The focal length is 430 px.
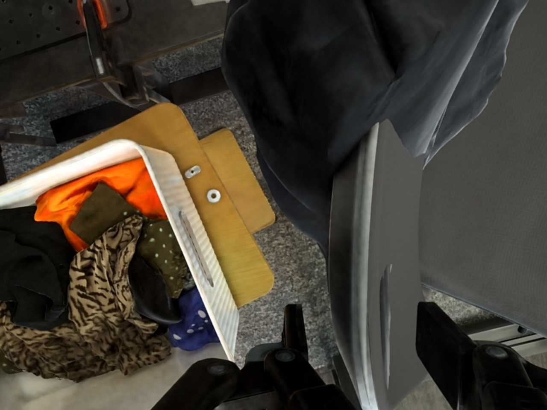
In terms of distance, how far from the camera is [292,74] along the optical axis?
129 mm

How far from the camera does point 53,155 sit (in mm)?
1273

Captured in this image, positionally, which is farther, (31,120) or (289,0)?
(31,120)

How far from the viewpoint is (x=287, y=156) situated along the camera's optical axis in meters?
0.153

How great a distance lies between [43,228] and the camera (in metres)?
0.535

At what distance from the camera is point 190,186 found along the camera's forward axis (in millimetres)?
609

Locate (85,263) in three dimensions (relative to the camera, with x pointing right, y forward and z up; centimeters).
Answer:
(-24.1, 54.4, -7.5)

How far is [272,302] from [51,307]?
863mm

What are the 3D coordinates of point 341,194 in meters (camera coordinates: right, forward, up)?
(0.023, 0.144, 0.004)

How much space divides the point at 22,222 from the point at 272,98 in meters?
0.500

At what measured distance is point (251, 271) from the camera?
621 mm

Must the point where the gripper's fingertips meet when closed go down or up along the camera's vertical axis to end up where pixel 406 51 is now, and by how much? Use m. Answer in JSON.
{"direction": "up", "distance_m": 0.087}

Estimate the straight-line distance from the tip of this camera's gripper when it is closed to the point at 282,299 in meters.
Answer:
1.188

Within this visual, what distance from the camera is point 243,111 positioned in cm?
16.8

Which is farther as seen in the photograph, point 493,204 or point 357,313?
point 493,204

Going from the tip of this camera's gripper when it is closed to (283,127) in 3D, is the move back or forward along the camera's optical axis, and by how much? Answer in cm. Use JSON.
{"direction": "back", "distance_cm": 2.8}

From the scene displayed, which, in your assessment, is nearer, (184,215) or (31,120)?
(184,215)

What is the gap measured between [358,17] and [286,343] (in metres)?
0.098

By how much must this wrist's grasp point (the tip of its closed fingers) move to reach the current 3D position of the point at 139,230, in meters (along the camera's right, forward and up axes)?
(-0.197, 0.356, 0.015)

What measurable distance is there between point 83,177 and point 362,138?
48.1cm

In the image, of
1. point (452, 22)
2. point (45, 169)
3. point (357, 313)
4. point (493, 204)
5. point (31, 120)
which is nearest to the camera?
point (452, 22)

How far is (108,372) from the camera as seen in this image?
0.627 meters

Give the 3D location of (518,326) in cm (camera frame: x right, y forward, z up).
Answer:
(73.4, 127.5, -36.3)

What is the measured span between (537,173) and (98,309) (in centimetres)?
59.2

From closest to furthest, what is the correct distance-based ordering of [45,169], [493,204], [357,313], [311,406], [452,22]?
[311,406] → [452,22] → [357,313] → [45,169] → [493,204]

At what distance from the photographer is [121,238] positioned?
52.6 centimetres

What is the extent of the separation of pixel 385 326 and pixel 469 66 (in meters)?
0.142
